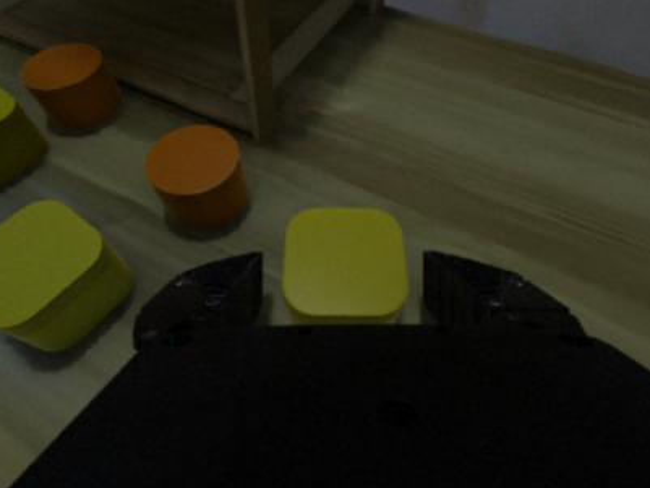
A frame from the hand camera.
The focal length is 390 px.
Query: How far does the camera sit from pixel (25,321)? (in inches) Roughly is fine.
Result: approximately 7 in
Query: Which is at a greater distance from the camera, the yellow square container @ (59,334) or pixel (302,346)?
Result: the yellow square container @ (59,334)
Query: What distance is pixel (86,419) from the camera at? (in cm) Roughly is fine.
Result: approximately 5 cm
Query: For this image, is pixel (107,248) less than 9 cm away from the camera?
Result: no
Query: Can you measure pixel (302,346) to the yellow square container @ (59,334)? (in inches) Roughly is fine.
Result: approximately 7 in
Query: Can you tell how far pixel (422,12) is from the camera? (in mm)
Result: approximately 372 mm
